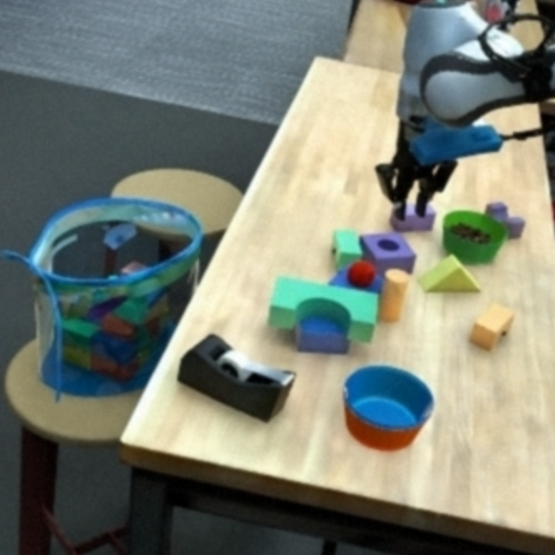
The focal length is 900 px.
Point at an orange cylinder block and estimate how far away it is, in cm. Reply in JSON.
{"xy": [395, 290], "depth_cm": 137.1}
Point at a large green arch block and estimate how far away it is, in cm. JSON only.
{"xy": [356, 315], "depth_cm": 127.6}
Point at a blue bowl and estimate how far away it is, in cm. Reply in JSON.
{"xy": [383, 398], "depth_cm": 123.0}
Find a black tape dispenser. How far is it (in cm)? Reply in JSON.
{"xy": [196, 366], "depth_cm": 117.9}
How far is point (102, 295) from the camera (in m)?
1.48
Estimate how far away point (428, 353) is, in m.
1.35
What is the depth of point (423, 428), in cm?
121.0
